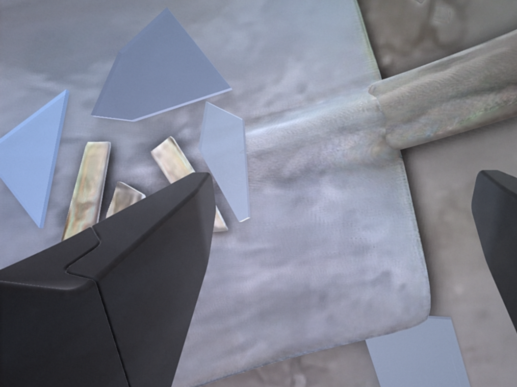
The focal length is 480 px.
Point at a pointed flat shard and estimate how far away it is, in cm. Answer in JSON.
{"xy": [216, 145], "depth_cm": 24.7}
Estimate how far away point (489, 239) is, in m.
0.101
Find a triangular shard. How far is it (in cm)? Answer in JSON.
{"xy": [28, 151], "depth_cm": 25.3}
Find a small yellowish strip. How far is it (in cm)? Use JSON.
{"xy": [91, 176], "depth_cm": 25.2}
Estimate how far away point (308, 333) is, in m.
0.248
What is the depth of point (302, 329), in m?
0.249
